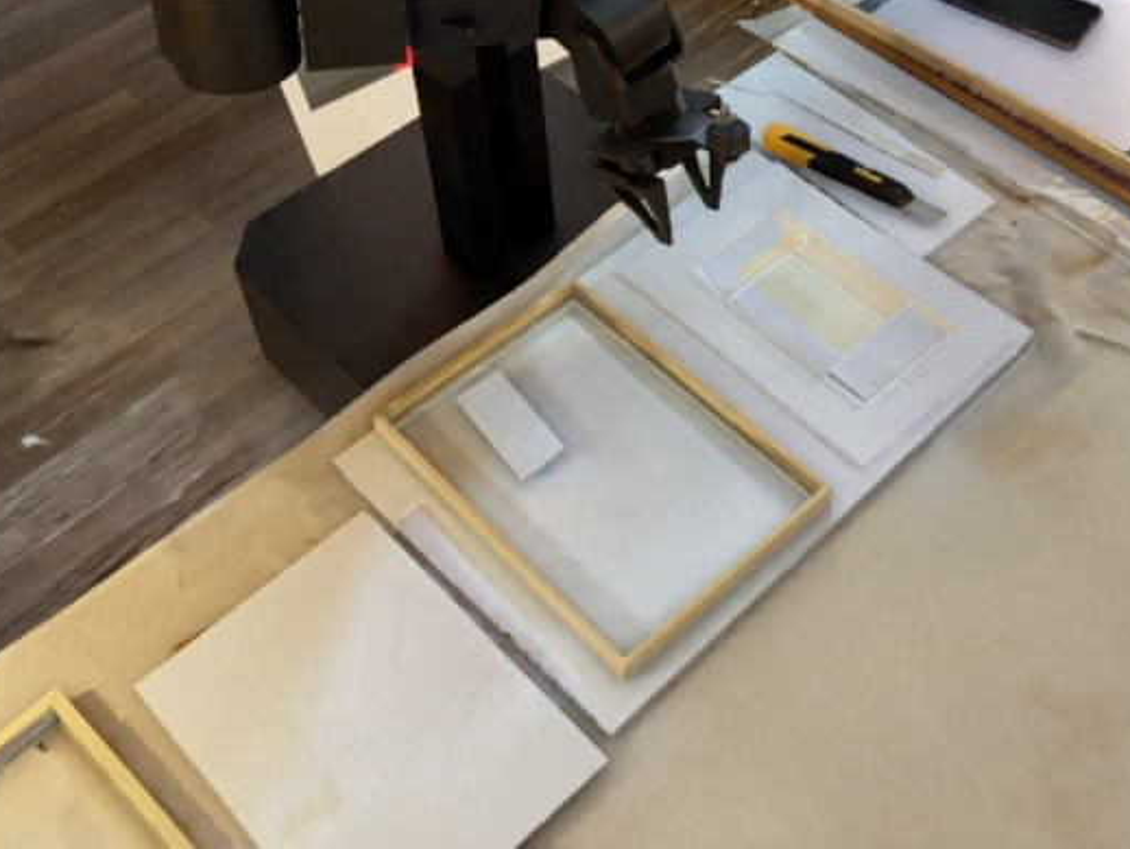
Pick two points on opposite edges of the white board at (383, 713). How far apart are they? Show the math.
Real size ≈ 19.2 cm
Endpoints: (251, 836), (477, 626)
Apparent size = √((477 - 251)² + (836 - 626)²) = 309 px
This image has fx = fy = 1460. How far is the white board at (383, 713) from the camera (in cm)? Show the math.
Depth = focal length × real size / apparent size = 1460 × 19.2 / 309 = 90.7 cm
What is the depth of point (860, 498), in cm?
107.9
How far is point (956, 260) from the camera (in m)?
1.246
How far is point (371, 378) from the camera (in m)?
1.947
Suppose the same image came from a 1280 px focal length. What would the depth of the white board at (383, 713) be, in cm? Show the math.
Depth = focal length × real size / apparent size = 1280 × 19.2 / 309 = 79.5 cm
